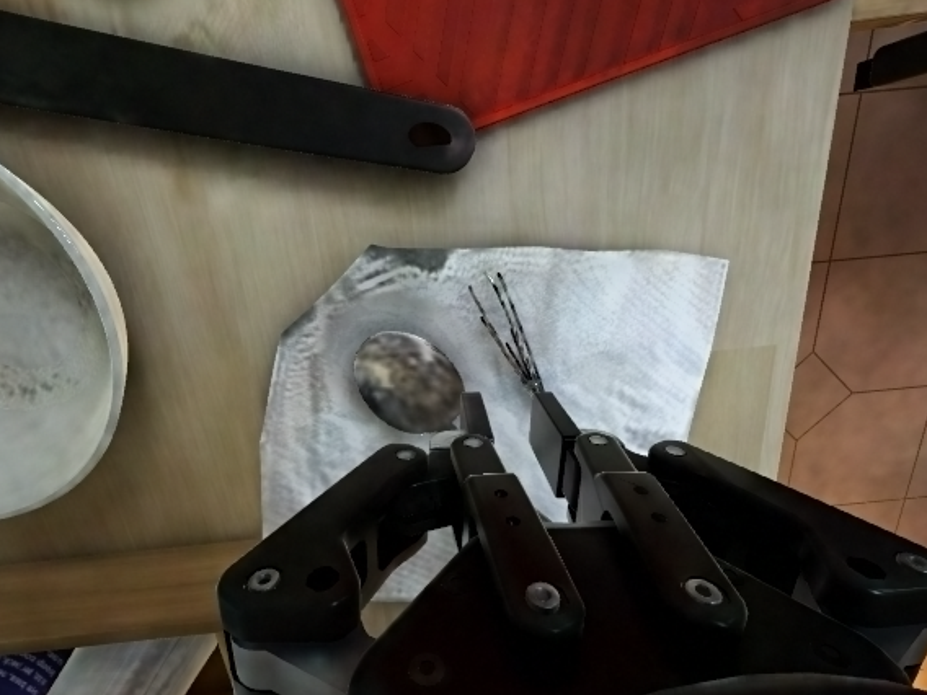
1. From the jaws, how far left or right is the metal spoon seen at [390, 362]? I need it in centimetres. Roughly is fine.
left: 4 cm
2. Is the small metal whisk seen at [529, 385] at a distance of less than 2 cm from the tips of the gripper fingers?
no
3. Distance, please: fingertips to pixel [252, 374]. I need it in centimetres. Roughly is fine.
approximately 12 cm
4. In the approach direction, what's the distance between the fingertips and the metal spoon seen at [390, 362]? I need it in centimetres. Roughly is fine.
approximately 3 cm
